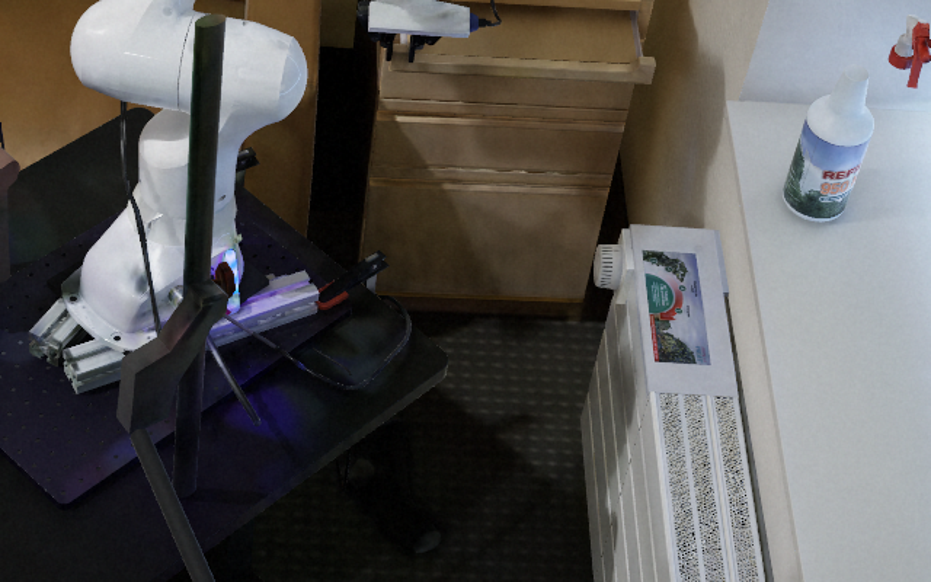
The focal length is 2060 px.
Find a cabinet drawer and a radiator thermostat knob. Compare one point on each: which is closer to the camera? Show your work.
Cabinet drawer: pixel (518, 255), depth ≈ 340.0 cm
Radiator thermostat knob: pixel (608, 264), depth ≈ 286.2 cm
Comparison: 286.2 < 340.0
Closer: radiator thermostat knob
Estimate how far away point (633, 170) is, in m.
3.567
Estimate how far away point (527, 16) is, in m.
3.028
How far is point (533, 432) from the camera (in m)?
3.405
